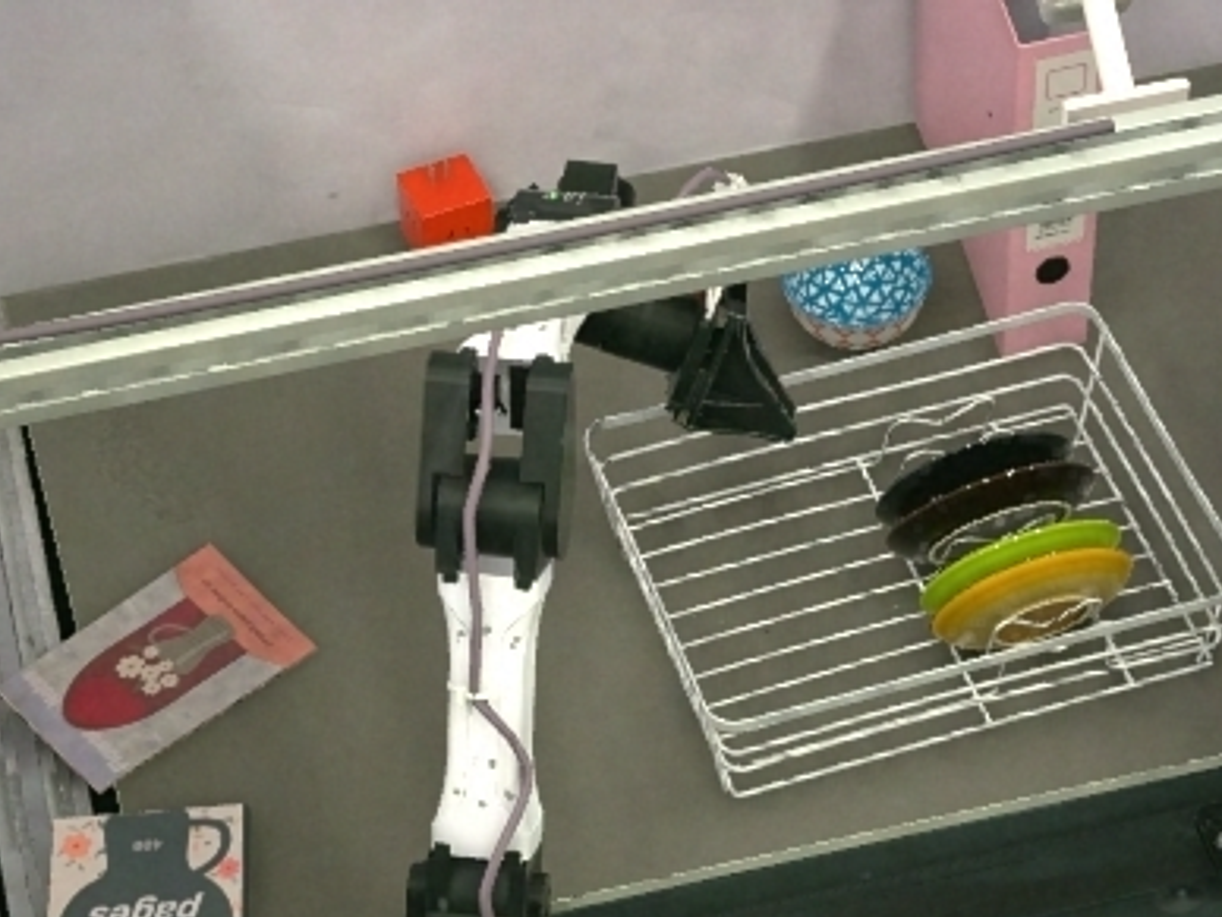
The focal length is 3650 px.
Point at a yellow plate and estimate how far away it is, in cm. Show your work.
Position in the image: (974, 625)
Edges: (938, 637), (1133, 559)
Size in pixels = √((1133 − 938)² + (637 − 559)²) = 210 px
Real size ≈ 14.7 cm
Distance from the camera = focal length × real size / size in pixels = 3650 × 14.7 / 210 = 255.5 cm
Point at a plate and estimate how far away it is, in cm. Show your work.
Position in the image: (1062, 496)
Edges: (890, 551), (1095, 472)
Size in pixels = √((1095 − 890)² + (551 − 472)²) = 220 px
Real size ≈ 15.8 cm
Distance from the camera = focal length × real size / size in pixels = 3650 × 15.8 / 220 = 262.1 cm
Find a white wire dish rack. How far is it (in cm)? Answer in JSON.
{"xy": [886, 688], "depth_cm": 247.9}
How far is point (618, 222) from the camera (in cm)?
156.5
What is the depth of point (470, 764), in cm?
230.8
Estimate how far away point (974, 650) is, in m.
2.648
